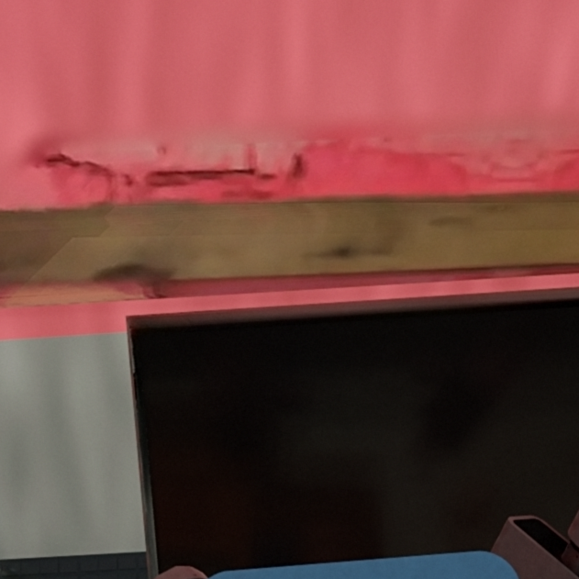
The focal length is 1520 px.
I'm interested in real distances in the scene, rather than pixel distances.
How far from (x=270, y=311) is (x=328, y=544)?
0.243 metres

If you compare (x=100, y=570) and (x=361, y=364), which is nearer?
(x=361, y=364)

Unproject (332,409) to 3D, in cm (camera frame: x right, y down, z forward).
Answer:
(3.6, 9.9, 125.0)

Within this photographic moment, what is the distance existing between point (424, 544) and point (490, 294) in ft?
0.830

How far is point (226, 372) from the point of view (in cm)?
122.1

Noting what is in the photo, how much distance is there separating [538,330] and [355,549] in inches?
10.41

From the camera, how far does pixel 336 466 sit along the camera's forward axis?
128.3cm

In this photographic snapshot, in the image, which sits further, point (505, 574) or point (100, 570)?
point (100, 570)

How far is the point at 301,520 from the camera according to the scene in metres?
1.312

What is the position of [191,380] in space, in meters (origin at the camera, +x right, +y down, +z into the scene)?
(-0.079, 0.073, 1.222)

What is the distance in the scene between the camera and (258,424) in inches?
49.29

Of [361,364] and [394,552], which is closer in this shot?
[361,364]

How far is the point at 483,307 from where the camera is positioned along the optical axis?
1.208 meters

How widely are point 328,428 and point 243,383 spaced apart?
8.5cm

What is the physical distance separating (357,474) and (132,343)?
9.16 inches

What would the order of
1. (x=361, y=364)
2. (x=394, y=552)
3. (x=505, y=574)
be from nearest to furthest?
(x=505, y=574)
(x=361, y=364)
(x=394, y=552)

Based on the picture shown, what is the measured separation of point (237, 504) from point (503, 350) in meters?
0.263

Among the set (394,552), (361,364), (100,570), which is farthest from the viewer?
(100,570)

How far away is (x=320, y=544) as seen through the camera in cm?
132.8

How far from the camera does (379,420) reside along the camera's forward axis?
4.136ft

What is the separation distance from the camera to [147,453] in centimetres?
125.8

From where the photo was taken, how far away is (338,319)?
1.202m

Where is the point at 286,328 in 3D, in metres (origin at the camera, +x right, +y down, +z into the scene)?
(-0.002, 0.031, 1.203)
